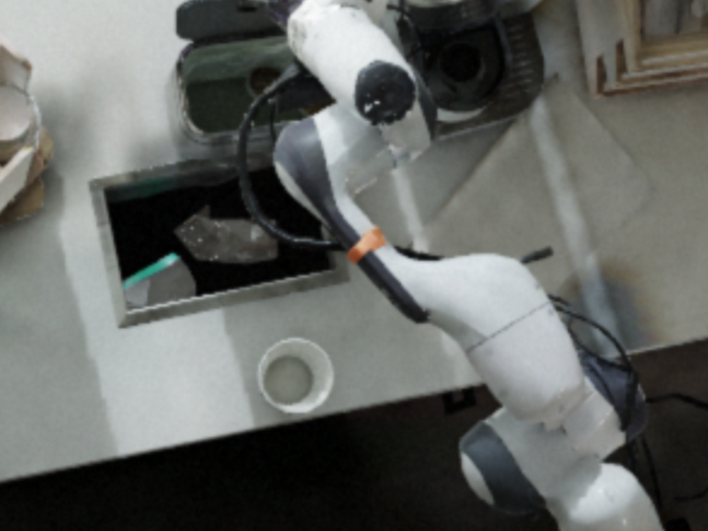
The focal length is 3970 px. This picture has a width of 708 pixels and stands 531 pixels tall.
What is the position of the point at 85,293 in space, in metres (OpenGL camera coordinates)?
(-0.323, -0.033, -4.784)

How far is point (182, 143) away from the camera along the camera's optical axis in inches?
185.99

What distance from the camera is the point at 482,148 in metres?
4.846

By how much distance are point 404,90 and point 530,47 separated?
617 mm

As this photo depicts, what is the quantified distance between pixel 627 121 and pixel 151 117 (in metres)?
0.584

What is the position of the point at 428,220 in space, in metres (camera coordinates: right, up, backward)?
(0.091, 0.054, -4.833)

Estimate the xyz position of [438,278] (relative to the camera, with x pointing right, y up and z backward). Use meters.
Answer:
(0.091, -0.014, -4.286)

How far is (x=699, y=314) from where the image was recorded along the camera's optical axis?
4.859 metres

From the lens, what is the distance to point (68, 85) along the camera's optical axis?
4800 millimetres

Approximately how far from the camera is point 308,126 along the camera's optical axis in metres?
4.301

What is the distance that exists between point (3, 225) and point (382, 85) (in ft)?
2.401

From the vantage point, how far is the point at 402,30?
4.551 m

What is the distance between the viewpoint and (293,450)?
5668mm

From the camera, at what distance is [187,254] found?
5.101m

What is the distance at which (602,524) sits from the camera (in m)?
4.332
